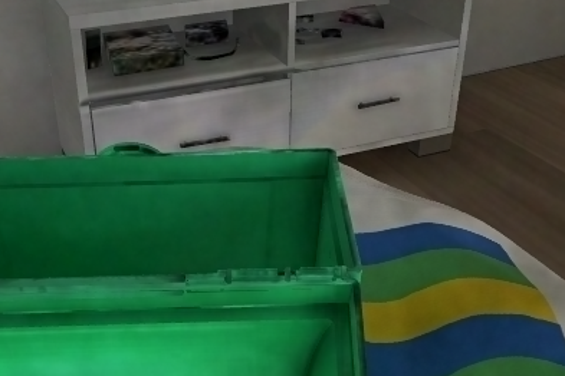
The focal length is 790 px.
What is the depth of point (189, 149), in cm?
210.6
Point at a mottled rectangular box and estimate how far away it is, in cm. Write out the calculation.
Position in the image: (125, 56)
Edge pixels: (106, 55), (179, 43)
Span in pixels = sqrt((179 - 106)^2 + (55 - 43)^2) = 74 px
Real span ≈ 19.9 cm
Distance = focal length * real span / span in pixels = 790 * 19.9 / 74 = 212.4 cm
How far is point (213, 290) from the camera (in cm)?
19.9
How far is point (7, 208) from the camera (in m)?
0.272
